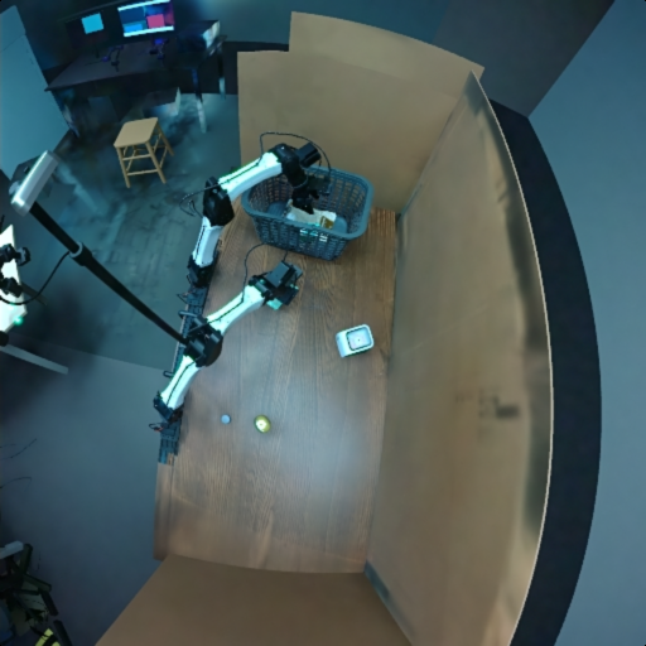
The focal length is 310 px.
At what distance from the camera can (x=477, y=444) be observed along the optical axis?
20.92 inches

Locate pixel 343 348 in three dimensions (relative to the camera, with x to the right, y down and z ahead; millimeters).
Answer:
(75, 93, 1123)

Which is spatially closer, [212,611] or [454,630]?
[454,630]

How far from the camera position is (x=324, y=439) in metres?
1.069

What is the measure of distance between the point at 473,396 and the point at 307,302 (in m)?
0.765

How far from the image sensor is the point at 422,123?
89.6 centimetres

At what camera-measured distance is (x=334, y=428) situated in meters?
1.086

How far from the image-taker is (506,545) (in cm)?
36.1

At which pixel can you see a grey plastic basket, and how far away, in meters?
(278, 207), 1.287 meters

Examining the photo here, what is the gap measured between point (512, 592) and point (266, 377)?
976 millimetres

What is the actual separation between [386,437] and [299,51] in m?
1.331

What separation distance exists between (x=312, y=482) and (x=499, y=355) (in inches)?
31.47

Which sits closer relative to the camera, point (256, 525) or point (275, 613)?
point (275, 613)

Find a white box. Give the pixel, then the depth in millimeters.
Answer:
(350, 345), 1117 millimeters

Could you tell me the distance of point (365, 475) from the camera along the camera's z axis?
1050 mm

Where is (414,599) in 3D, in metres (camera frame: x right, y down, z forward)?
(0.232, 0.702, 0.553)

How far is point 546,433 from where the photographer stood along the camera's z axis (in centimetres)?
35.9

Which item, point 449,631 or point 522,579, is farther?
point 449,631

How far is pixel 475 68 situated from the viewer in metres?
0.643
